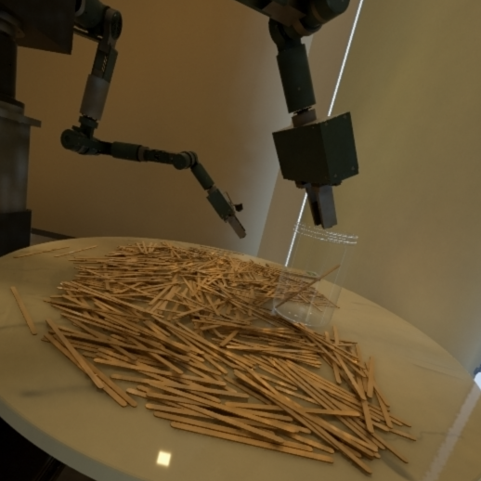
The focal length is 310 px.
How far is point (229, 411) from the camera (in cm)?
27.9
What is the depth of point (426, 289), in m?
0.616
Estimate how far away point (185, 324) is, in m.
0.438
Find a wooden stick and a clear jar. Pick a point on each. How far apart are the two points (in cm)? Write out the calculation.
Wooden stick: at (304, 452), depth: about 25.7 cm
Clear jar: at (331, 257), depth: about 48.2 cm
Difference across the image: about 20.4 cm
Depth difference = 48.2 - 25.7 = 22.5 cm
Straight-line distance = sqrt(difference across the image^2 + depth difference^2) = sqrt(20.4^2 + 22.5^2) = 30.4 cm
